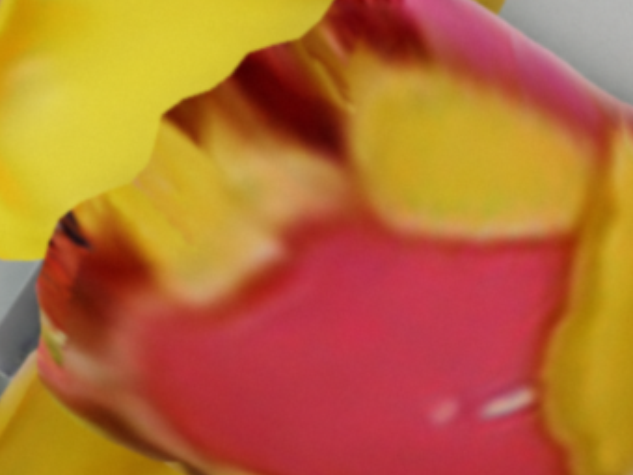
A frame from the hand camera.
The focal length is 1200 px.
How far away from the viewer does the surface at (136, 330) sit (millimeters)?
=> Approximately 111 millimeters.
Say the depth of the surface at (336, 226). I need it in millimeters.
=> Approximately 108 millimeters.
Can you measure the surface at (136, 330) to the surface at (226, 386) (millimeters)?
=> Approximately 10 millimeters.
